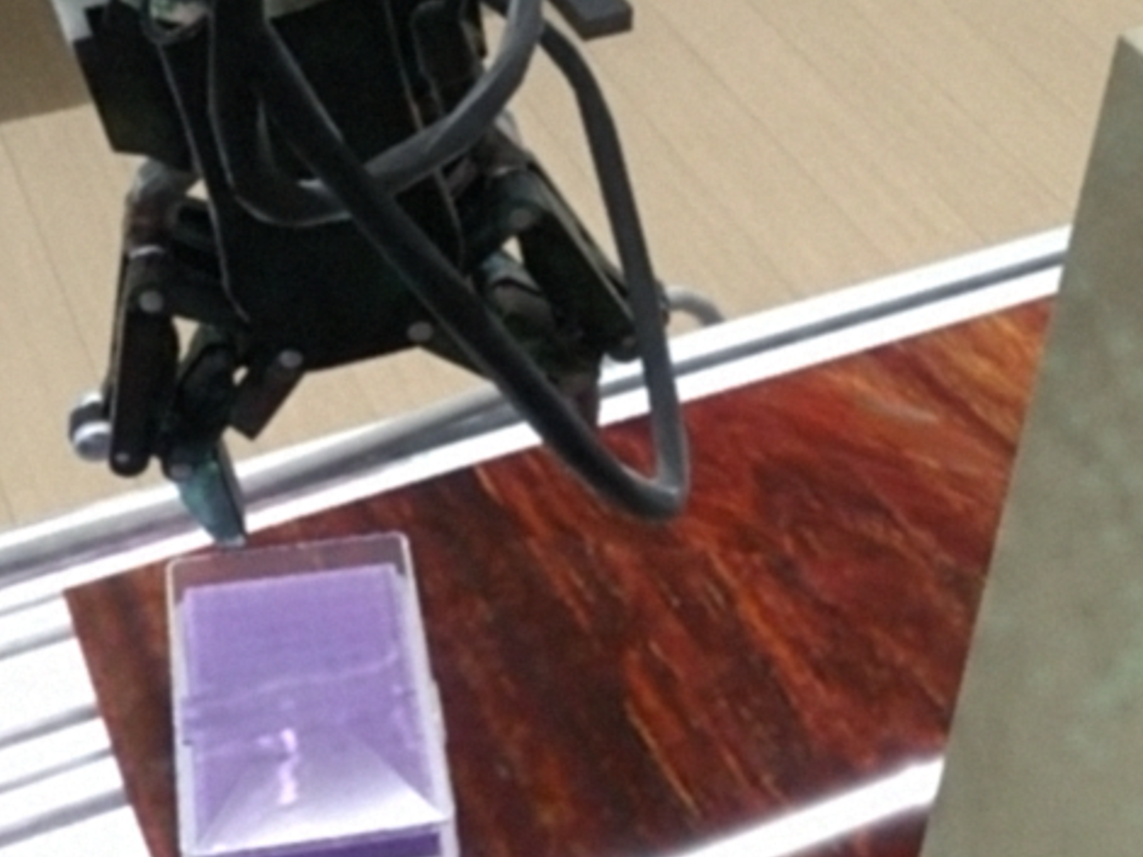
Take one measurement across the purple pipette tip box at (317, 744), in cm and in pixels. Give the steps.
Real span ≈ 8.4 cm
Opposite edges: (177, 761), (444, 730)
Span in pixels = sqrt((444 - 177)^2 + (761 - 730)^2) = 269 px
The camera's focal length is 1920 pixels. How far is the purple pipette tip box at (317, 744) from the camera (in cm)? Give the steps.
Depth = focal length * real span / span in pixels = 1920 * 8.4 / 269 = 60.0 cm
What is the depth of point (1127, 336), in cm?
35.3
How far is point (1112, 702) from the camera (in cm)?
38.8
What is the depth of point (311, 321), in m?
0.470
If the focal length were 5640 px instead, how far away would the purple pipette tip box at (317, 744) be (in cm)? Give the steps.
Depth = focal length * real span / span in pixels = 5640 * 8.4 / 269 = 176.1 cm
